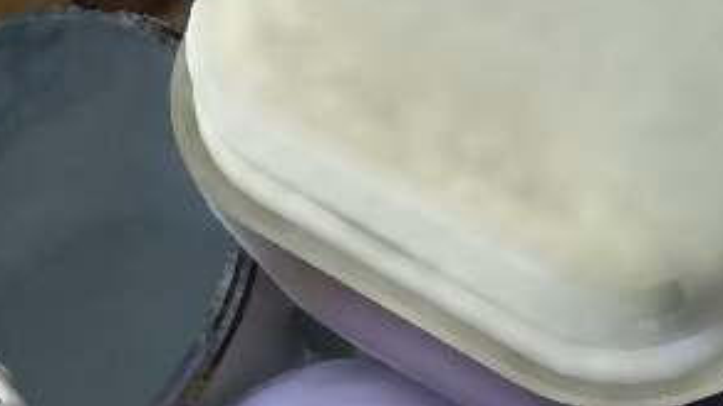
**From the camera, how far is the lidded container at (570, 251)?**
81.7 centimeters

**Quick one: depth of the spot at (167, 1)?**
132.8 centimeters

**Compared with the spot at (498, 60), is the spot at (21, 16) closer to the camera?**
no

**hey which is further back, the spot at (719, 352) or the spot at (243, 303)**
the spot at (243, 303)

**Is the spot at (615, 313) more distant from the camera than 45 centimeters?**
yes

